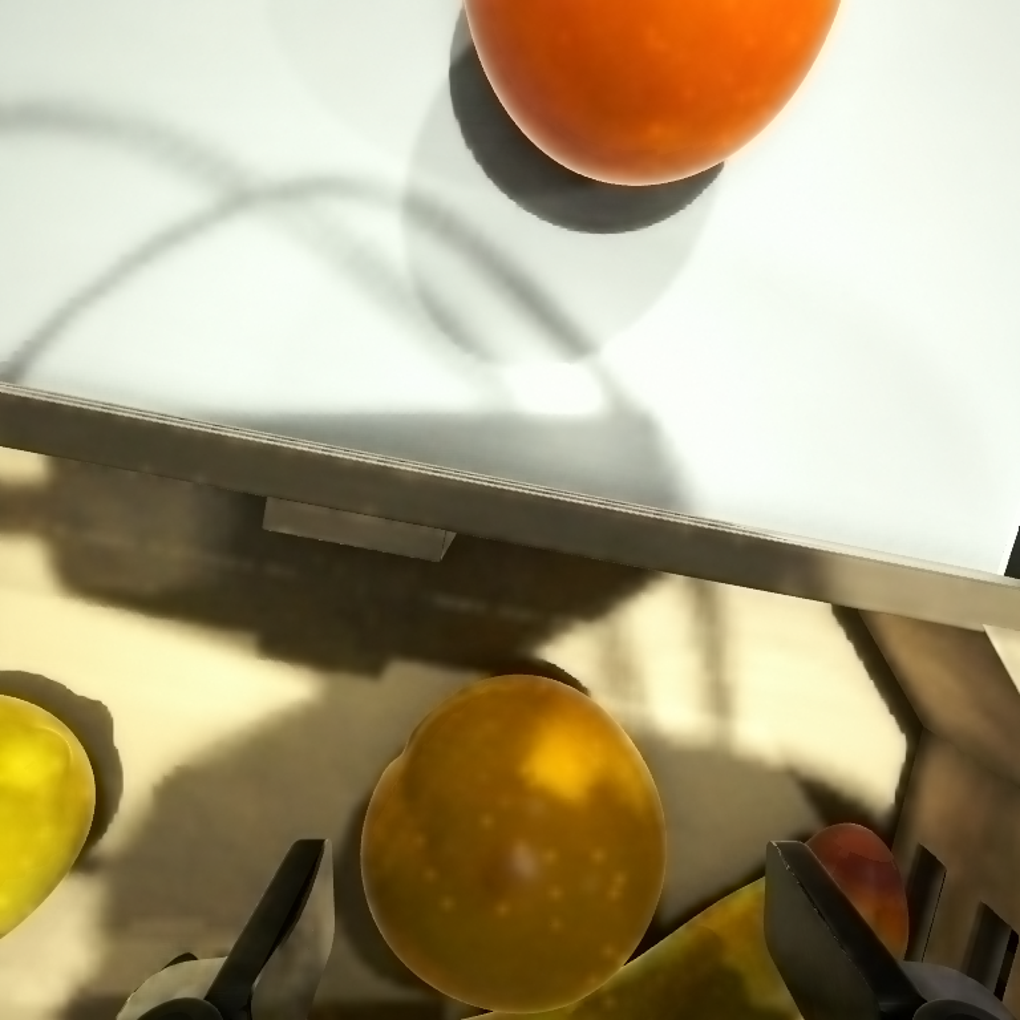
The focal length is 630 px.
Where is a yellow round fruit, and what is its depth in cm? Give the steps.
Position in the image: (493, 854)
Edge pixels: (394, 759), (643, 936)
Size in pixels = sqrt((643 - 394)**2 + (936 - 759)**2) = 305 px
Actual size ~ 5.4 cm
Depth = focal length * actual size / size in pixels = 630 * 5.4 / 305 = 11.2 cm
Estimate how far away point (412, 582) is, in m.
0.154
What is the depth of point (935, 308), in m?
0.156
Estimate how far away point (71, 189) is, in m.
0.151
